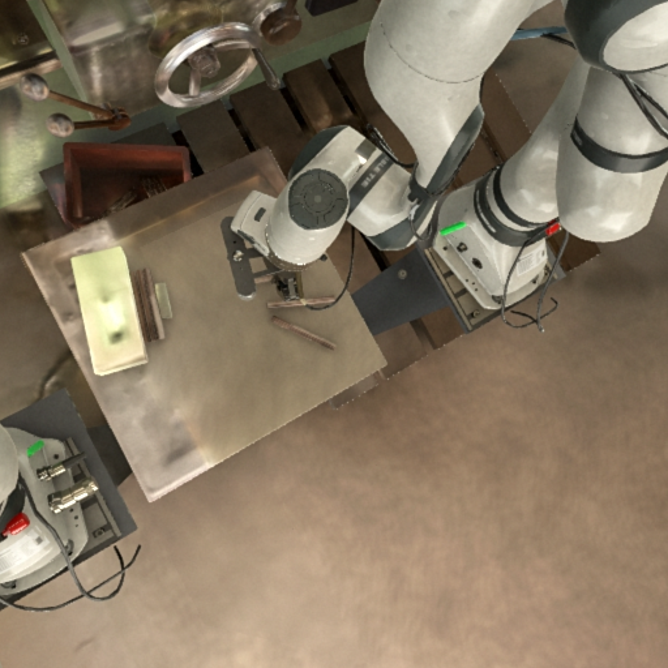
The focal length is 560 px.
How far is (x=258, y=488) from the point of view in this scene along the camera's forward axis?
5.389 feet

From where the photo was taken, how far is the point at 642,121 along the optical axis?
0.549m

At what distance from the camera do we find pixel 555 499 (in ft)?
6.111

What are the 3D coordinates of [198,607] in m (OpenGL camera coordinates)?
(-0.375, -0.753, -1.565)

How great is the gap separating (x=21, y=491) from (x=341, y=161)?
55.8 centimetres

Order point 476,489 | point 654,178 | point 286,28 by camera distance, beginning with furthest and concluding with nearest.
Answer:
point 476,489 → point 286,28 → point 654,178

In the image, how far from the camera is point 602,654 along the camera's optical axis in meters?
1.833

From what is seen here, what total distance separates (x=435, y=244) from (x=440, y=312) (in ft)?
2.465

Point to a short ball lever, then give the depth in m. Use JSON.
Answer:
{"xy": [55, 121], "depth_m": 0.863}

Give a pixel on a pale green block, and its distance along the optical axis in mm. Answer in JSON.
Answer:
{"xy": [103, 279], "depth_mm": 873}

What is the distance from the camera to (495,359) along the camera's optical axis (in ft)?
6.153

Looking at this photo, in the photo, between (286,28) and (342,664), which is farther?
(342,664)

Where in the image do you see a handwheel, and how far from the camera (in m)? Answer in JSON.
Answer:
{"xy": [202, 65], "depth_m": 0.939}

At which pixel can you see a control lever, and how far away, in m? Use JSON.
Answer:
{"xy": [281, 20], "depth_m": 1.011}

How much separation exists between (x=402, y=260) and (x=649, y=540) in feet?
4.644

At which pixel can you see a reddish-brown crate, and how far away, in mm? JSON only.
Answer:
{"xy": [101, 182], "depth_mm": 1505}

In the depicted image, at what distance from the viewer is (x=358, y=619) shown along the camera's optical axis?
166.6 centimetres

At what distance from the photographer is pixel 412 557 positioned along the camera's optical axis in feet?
5.666

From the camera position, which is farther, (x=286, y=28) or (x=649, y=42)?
(x=286, y=28)

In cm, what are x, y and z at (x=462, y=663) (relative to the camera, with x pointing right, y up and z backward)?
(37.6, -97.1, -172.4)

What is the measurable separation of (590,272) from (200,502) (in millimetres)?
1517

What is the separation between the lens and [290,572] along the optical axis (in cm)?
163.6
